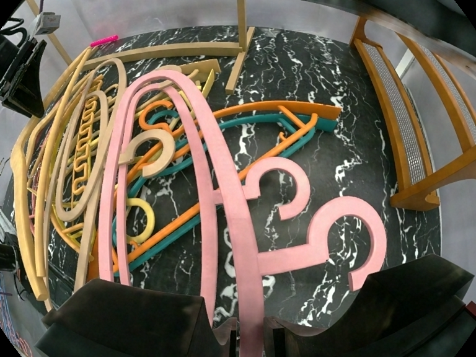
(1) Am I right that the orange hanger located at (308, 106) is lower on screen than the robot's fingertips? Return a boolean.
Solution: False
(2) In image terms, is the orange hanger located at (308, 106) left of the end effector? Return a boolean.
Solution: False
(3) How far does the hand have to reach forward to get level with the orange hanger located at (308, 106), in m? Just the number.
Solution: 0.172
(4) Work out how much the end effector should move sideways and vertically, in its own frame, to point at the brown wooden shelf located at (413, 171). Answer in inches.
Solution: right 10.8; up 3.1
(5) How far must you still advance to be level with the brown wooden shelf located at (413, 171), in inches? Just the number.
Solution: 5.2
